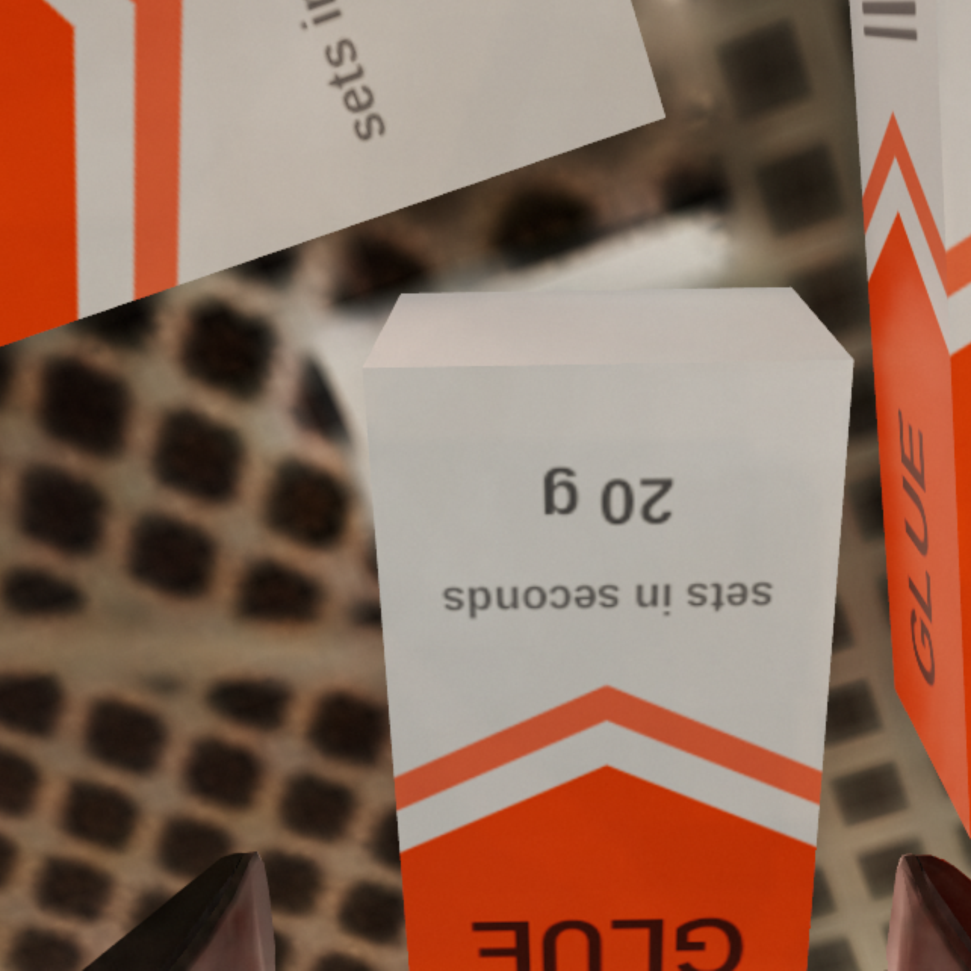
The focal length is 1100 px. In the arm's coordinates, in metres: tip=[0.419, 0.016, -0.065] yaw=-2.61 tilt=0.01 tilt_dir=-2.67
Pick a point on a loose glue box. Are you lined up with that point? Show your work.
Loose glue box: at (567, 796)
Going straight down, the gripper lands at: (570, 858)
Gap right in the image ~ -0.001 m
Gap up in the image ~ 0.006 m
Image right, in the arm's axes = (cos(yaw), sin(yaw)) = (cos(-2.61), sin(-2.61)) = (-0.862, -0.507)
Image up, in the arm's axes = (-sin(yaw), cos(yaw)) = (0.507, -0.862)
Move = gap right * image right + gap up * image up = -0.001 * (-0.862, -0.507) + 0.006 * (0.507, -0.862) = (0.004, -0.005) m
Goal = tip + move = (0.419, 0.016) + (0.004, -0.005) = (0.423, 0.011) m
Length of the move = sqrt(0.004**2 + (-0.005)**2) = 0.006 m
Lined up (within 0.02 m)? 0.006 < 0.02, so yes
